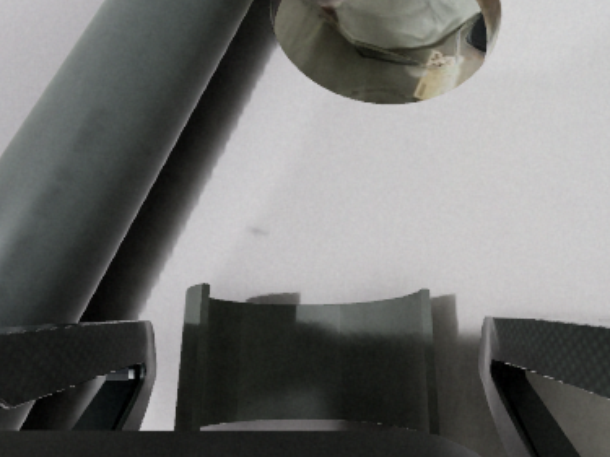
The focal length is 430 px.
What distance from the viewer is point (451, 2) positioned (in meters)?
0.435

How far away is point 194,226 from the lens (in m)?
0.129

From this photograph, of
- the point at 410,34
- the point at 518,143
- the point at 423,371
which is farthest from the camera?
the point at 410,34

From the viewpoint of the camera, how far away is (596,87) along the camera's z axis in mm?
139

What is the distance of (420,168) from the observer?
0.433 ft

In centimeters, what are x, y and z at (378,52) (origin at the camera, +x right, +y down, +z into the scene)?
(7.7, -18.3, 44.9)

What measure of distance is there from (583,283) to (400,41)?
361mm

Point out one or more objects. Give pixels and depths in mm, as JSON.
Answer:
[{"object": "grey curved pipe segment", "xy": [244, 363], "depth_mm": 110}]

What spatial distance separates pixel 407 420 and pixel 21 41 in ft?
0.556

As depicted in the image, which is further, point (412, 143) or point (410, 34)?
point (410, 34)

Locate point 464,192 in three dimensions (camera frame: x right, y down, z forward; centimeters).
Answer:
(4.9, -1.1, 12.9)

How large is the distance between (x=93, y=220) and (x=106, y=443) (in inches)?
3.73

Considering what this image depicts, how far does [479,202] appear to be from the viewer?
0.420ft

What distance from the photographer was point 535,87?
5.48 inches

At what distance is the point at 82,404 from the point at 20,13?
0.133 meters

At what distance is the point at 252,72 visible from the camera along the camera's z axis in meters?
0.144

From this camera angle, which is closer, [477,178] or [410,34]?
[477,178]

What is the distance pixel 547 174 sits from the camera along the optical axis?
0.130 metres
